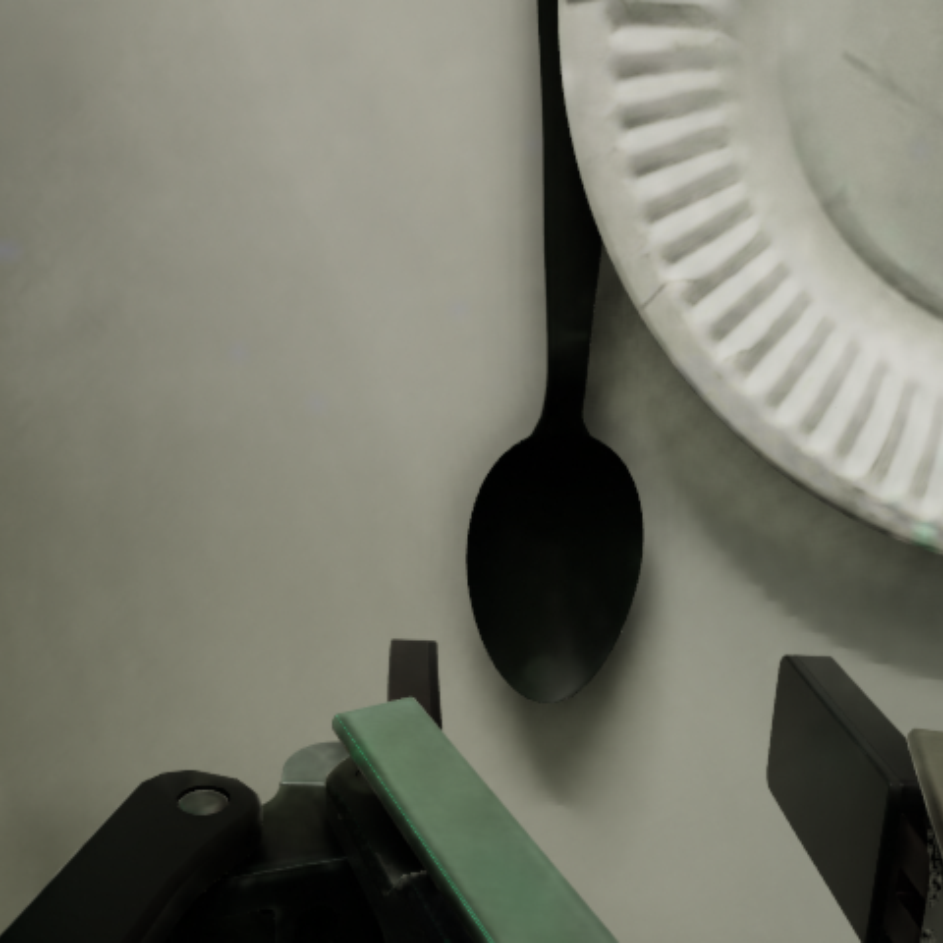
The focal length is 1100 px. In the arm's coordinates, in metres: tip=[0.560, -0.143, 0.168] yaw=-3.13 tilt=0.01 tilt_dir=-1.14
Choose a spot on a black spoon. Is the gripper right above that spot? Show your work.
Black spoon: at (578, 541)
Spot straight below the gripper: (537, 535)
Error right in the picture ≈ 0.009 m
Error up in the picture ≈ -0.001 m
Picture right, in the arm's axes = (cos(yaw), sin(yaw)) = (cos(-3.13), sin(-3.13)) = (-1.000, -0.012)
Picture up, in the arm's axes = (-sin(yaw), cos(yaw)) = (0.012, -1.000)
Move = error right × picture right + error up × picture up = 0.009 × (-1.000, -0.012) + (-0.001) × (0.012, -1.000) = (-0.009, 0.001) m
New position = tip + move = (0.560, -0.143) + (-0.009, 0.001) = (0.551, -0.142) m
Length of the move = √((-0.009)² + 0.001²) = 0.009 m
Lined up (within 0.02 m)? 0.009 < 0.02, so yes
